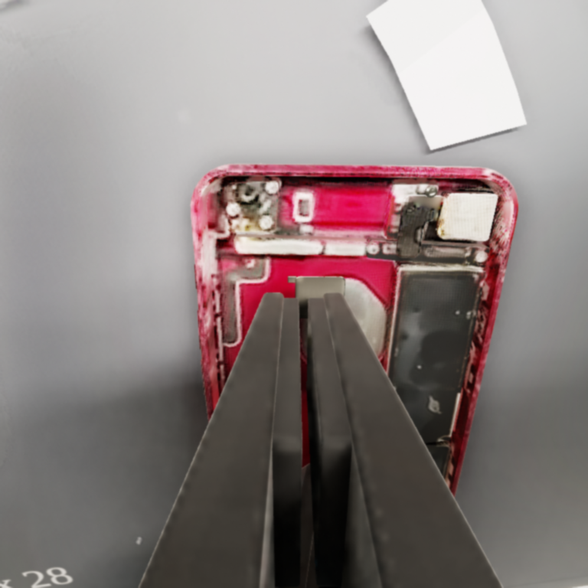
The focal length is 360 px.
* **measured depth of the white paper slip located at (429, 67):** 7 cm
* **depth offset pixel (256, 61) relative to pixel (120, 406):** -3 cm
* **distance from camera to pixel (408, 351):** 8 cm
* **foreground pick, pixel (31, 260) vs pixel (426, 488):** pixel (426, 488)
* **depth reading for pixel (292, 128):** 7 cm
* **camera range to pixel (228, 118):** 7 cm
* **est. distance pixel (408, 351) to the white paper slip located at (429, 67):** 6 cm
